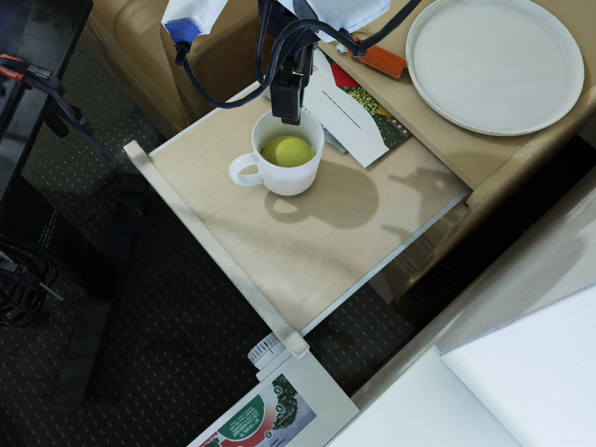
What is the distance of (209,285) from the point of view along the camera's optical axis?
137.4 centimetres

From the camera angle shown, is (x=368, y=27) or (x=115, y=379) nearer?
(x=368, y=27)

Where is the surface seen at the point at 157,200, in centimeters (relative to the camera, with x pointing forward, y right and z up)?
(146.5, -40.4, 6.5)

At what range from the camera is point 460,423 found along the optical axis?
0.55 meters

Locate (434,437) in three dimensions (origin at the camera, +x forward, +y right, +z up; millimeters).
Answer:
(541, 145, -228)

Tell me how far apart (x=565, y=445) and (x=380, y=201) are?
37.7 cm

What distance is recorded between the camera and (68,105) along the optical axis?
2.471 ft

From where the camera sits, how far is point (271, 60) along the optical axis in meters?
0.36

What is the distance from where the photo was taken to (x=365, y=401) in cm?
77.7

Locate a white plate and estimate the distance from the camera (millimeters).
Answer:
[506, 45], 783 millimeters

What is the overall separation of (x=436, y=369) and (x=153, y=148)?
119.3cm

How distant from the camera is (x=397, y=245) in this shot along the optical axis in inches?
27.69

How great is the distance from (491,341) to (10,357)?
126.0cm

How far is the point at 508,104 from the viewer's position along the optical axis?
2.439 ft

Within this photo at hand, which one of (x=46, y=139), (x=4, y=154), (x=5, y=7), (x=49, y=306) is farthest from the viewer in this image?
(x=46, y=139)

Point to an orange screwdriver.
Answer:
(384, 56)

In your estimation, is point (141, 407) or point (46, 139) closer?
point (141, 407)

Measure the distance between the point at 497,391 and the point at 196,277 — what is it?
999 millimetres

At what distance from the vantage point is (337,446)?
1.755 ft
